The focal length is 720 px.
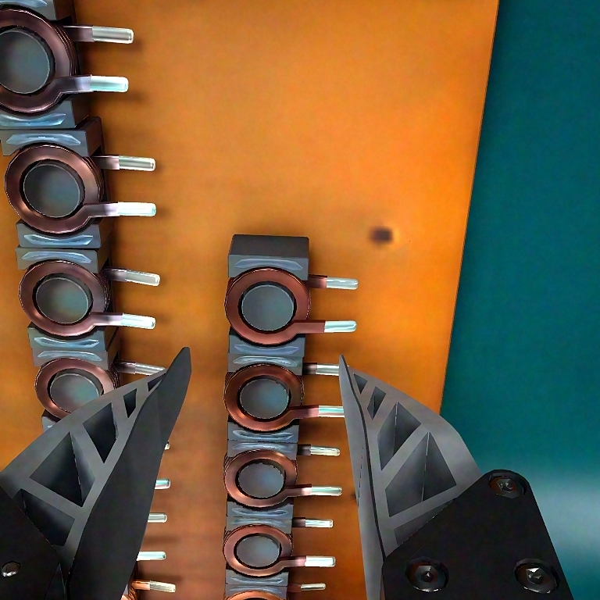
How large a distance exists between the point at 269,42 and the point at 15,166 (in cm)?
7.4

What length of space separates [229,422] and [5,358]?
77 mm

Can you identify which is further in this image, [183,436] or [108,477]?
[183,436]

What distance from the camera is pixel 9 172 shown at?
190 millimetres

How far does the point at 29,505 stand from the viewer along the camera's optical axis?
0.124m

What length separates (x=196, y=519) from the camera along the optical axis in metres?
0.267

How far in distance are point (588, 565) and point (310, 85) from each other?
0.734 ft

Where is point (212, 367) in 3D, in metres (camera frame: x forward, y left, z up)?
(0.236, 0.028, -0.022)

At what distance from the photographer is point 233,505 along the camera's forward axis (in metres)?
0.243

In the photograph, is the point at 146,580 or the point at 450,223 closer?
the point at 450,223

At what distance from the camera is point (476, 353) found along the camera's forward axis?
0.246 meters

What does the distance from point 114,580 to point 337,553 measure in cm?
16.0

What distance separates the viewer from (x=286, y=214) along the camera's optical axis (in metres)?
0.211

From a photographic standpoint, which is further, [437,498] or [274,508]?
[274,508]

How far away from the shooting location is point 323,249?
0.708 ft

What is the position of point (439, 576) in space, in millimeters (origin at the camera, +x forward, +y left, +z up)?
(98, -19, -37)

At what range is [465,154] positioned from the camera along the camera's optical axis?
0.662 ft

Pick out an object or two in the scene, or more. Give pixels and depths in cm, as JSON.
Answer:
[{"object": "copper coil core", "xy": [73, 320], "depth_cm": 21.0}]
